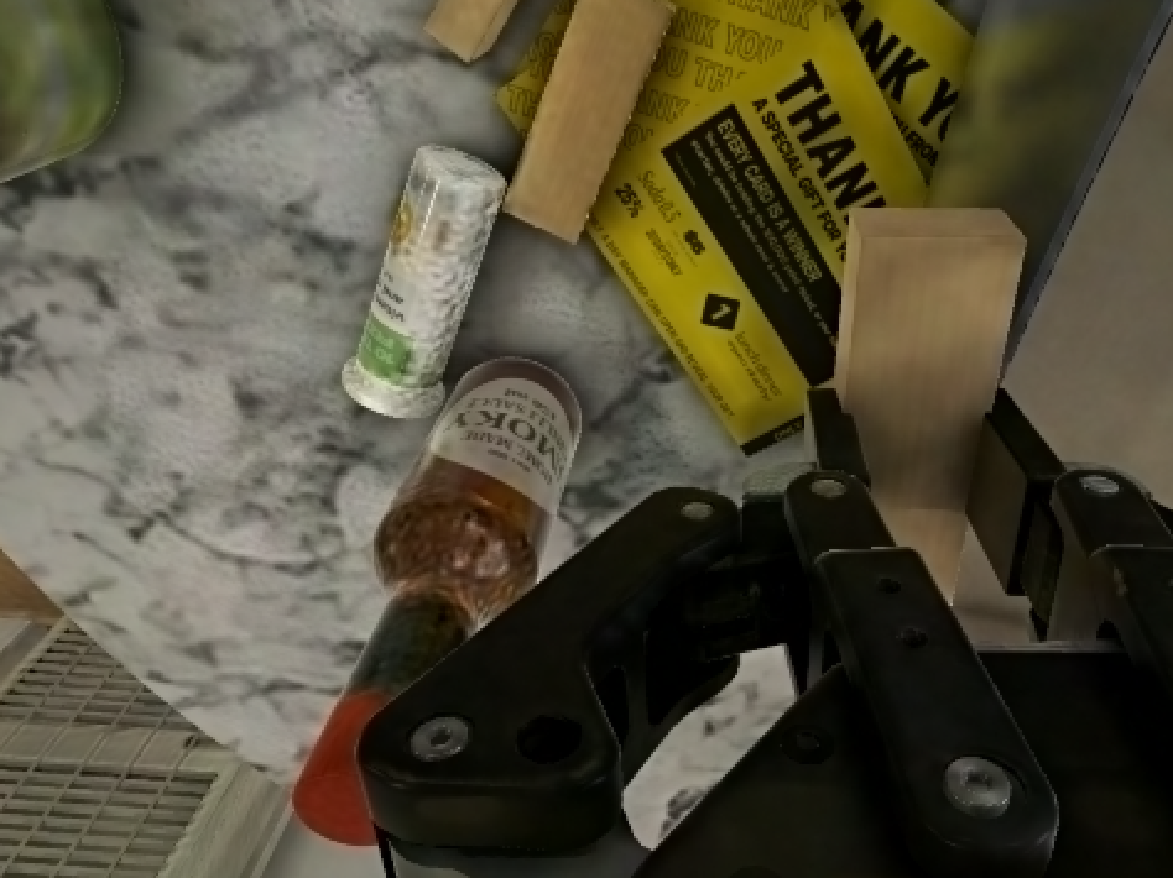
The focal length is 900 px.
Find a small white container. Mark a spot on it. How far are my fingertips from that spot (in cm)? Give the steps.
Where the fingertips would meet: pixel (898, 436), depth ≈ 17.0 cm
Small white container: pixel (394, 337), depth ≈ 29.5 cm
Forward = object depth - fingertip depth = 29.5 - 17.0 = 12.5 cm
Right of the fingertips ≈ -13.9 cm
Down from the fingertips ≈ -3.5 cm
Distance = sqrt(forward^2 + right^2 + down^2) = sqrt(12.5^2 + (-13.9)^2 + (-3.5)^2) = 19.0 cm
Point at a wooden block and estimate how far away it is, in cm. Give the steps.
Pixel: (614, 80)
Opposite edges: (545, 86), (628, 121)
Apparent span = sqrt((628 - 545)^2 + (121 - 86)^2) = 90 px
Actual span ≈ 2.6 cm
Depth = focal length * actual span / apparent span = 900 * 2.6 / 90 = 26.0 cm
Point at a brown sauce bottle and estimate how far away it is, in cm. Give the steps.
Pixel: (461, 513)
Opposite edges: (381, 518), (541, 564)
Apparent span = sqrt((541 - 381)^2 + (564 - 518)^2) = 166 px
Actual span ≈ 4.7 cm
Depth = focal length * actual span / apparent span = 900 * 4.7 / 166 = 25.5 cm
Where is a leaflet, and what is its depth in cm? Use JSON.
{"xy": [902, 18], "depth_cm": 26.6}
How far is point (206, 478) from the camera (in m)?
0.368
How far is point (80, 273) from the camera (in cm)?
32.2
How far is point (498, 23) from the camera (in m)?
0.261
